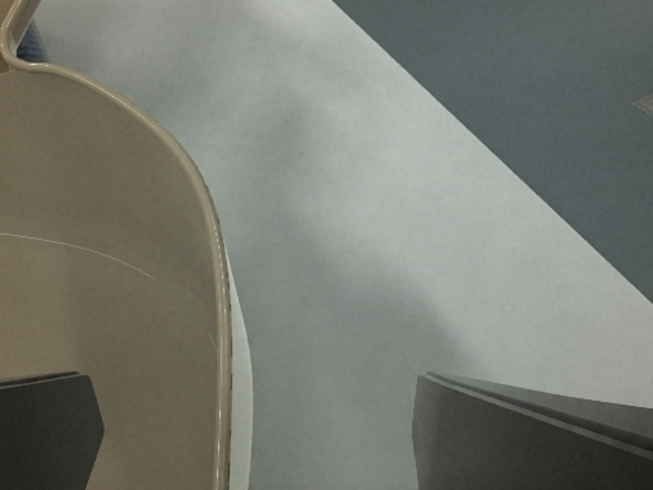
the surface at 103,350 further from lens than the surface at 288,15
[A] No [B] Yes
Answer:
A
how far apart the surface at 198,1 and the surface at 263,198
[A] 17.9 cm [B] 34.2 cm
Answer:
A
Please determine whether the surface at 263,198 is closer to the camera than the surface at 44,484.
[A] No [B] Yes
Answer:
A
depth from camera for the surface at 496,291
[A] 103.4 cm [B] 50.0 cm [C] 24.2 cm
Answer:
C
